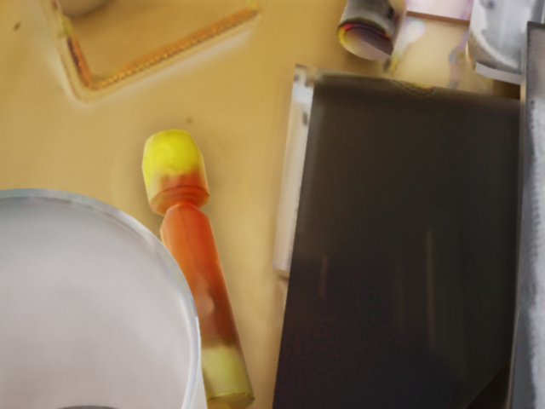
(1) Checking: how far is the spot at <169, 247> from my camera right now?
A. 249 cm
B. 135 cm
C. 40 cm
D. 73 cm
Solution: C. 40 cm
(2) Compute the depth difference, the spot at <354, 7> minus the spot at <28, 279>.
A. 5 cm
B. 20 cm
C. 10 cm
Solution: C. 10 cm
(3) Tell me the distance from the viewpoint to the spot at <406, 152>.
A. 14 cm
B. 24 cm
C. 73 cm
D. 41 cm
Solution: D. 41 cm
